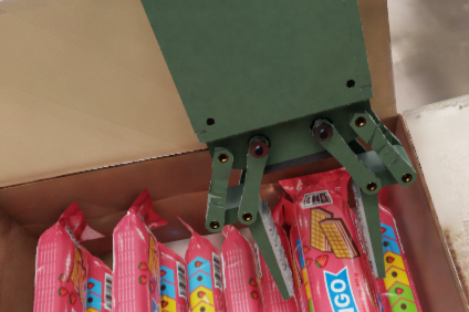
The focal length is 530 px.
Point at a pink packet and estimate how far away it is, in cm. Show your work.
Pixel: (330, 239)
Opposite edges: (313, 308), (371, 295)
Size in pixels = √((371 − 313)² + (308 − 295)²) = 59 px
Actual size ≈ 4.1 cm
Depth = focal length × actual size ÷ size in pixels = 530 × 4.1 ÷ 59 = 36.8 cm
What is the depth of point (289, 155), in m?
0.29
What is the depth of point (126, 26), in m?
0.34
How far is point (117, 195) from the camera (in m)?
0.40
